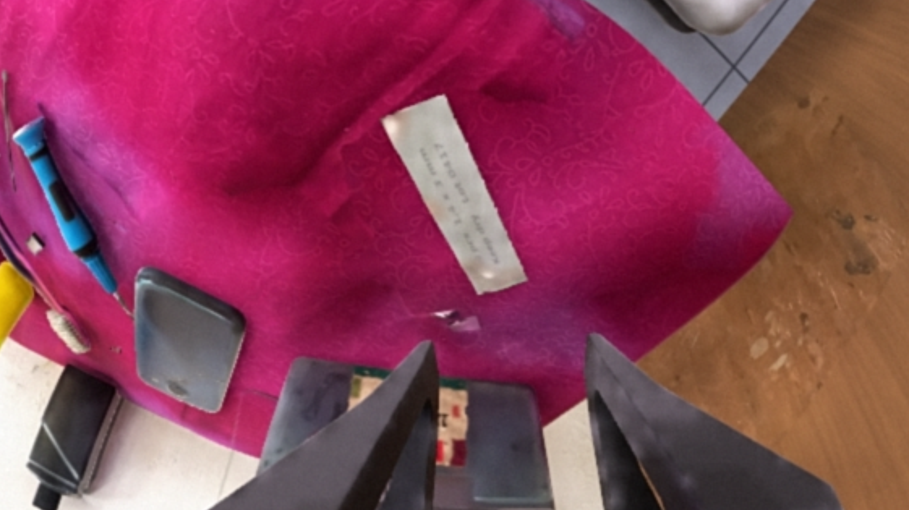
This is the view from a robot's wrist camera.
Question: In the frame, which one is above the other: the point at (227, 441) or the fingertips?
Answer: The fingertips

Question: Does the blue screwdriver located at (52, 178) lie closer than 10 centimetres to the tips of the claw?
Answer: Nope

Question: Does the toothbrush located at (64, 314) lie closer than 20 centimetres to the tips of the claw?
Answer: Nope

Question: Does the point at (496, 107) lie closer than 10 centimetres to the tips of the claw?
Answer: Yep

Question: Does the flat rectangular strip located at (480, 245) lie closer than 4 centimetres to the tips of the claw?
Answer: Nope

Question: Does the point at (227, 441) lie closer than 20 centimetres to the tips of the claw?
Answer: Nope

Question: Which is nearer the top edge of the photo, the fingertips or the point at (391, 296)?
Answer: The point at (391, 296)

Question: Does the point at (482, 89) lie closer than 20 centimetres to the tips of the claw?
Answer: Yep

